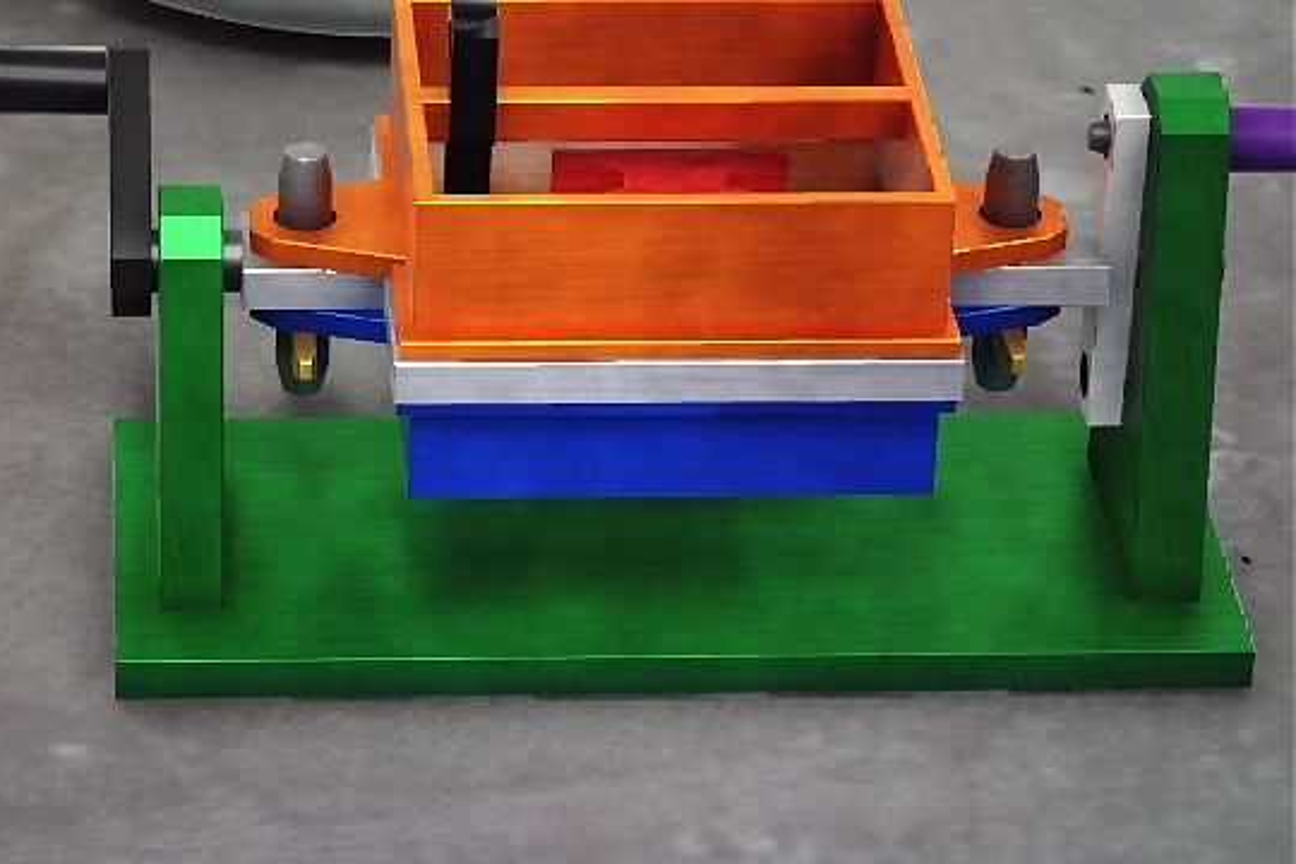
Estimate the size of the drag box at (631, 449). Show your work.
True size ≈ 11.5 cm
Opposite edges: (403, 451), (935, 448)
Apparent size = sqrt((935 - 403)^2 + (451 - 448)^2) = 532 px
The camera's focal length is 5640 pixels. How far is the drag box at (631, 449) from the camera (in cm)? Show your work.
Distance = focal length * true size / apparent size = 5640 * 11.5 / 532 = 121.9 cm
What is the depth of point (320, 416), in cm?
134.5
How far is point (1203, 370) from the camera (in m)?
1.25
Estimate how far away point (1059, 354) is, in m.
1.38
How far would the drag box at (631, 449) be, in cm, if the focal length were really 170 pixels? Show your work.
Distance = focal length * true size / apparent size = 170 * 11.5 / 532 = 3.7 cm
